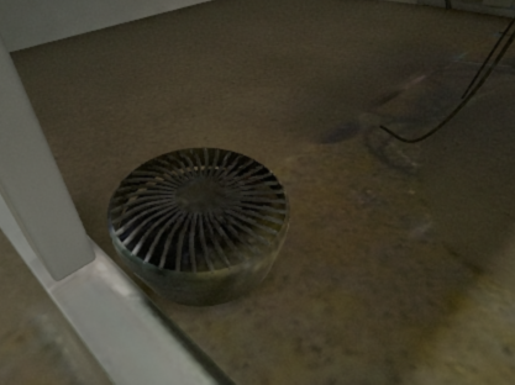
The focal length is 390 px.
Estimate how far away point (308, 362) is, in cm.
37.0
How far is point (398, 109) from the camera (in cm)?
77.0
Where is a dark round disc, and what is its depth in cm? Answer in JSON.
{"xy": [210, 210], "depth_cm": 42.2}
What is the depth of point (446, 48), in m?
1.025
